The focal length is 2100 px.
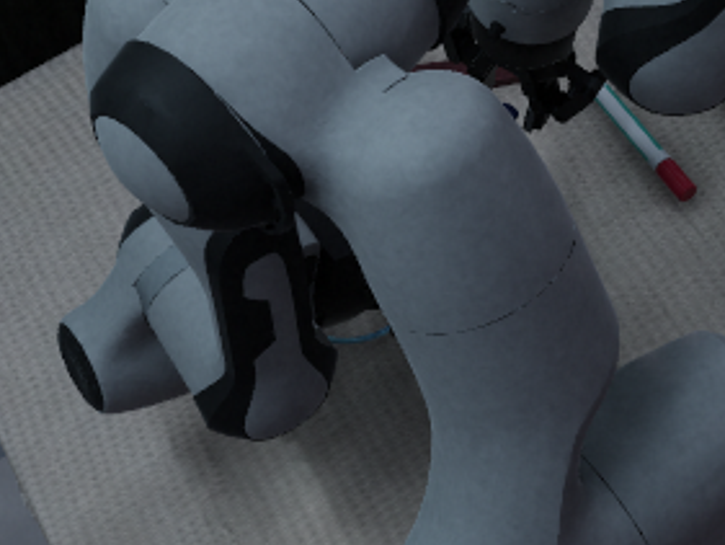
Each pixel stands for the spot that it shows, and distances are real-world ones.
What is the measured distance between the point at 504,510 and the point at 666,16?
329 millimetres

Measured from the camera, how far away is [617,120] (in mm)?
1714

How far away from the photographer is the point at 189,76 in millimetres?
1007

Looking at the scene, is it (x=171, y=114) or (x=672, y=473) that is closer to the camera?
(x=171, y=114)

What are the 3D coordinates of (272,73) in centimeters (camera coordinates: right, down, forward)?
(-4.4, -9.6, 101.6)

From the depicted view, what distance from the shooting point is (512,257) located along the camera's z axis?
1.026m

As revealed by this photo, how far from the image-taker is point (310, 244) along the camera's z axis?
4.870 feet

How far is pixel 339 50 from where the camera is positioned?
103.0 cm

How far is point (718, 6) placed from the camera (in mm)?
1224

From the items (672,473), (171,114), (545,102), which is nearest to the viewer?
(171,114)

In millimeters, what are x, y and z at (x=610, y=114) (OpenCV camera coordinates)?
(204, -129, 1721)

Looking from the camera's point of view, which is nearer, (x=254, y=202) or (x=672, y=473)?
(x=254, y=202)

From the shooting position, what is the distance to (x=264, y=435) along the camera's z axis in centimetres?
140.2

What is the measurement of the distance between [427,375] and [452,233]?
10.4 centimetres

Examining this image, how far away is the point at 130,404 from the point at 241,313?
8.50 inches

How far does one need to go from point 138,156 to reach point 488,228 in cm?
17.3

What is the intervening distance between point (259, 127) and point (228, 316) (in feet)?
0.953

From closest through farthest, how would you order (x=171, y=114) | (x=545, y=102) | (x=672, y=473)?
(x=171, y=114), (x=672, y=473), (x=545, y=102)

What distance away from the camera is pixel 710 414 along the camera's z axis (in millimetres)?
1156

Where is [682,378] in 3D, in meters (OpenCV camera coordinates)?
(0.179, 0.059, 1.168)

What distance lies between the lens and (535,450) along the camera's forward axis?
3.577 feet

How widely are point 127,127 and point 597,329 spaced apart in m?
0.262
